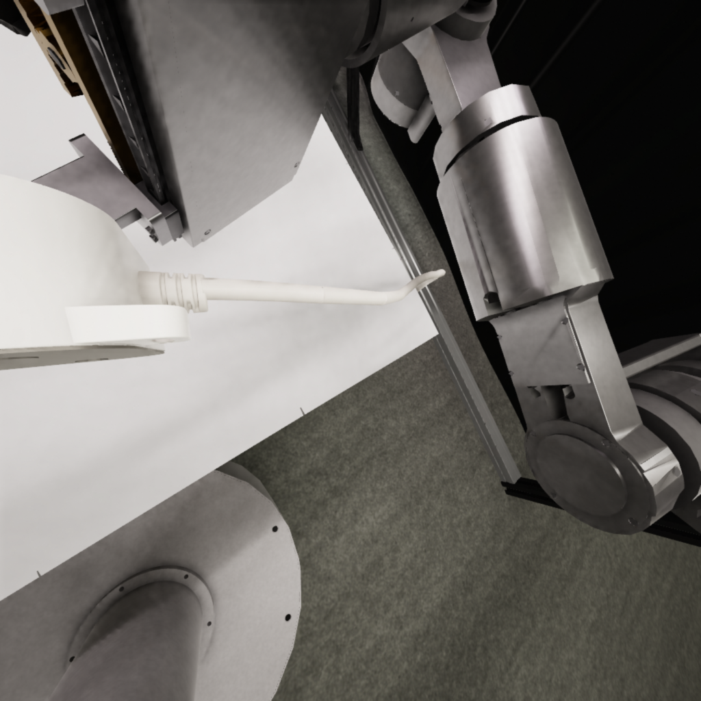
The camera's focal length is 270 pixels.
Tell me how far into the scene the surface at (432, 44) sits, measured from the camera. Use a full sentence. The surface at (432, 44) appears at a camera distance of 17.1 centimetres.
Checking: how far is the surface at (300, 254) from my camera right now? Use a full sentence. Measured from the camera, the surface at (300, 254) is 30.0 centimetres away.
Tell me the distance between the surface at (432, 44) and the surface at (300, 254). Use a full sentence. The estimated distance from the surface at (300, 254) to the surface at (432, 44) is 18.8 centimetres.
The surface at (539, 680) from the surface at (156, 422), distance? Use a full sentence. From the surface at (539, 680) to the surface at (156, 422) it is 171.3 centimetres.
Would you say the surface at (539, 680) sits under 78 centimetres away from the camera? No.
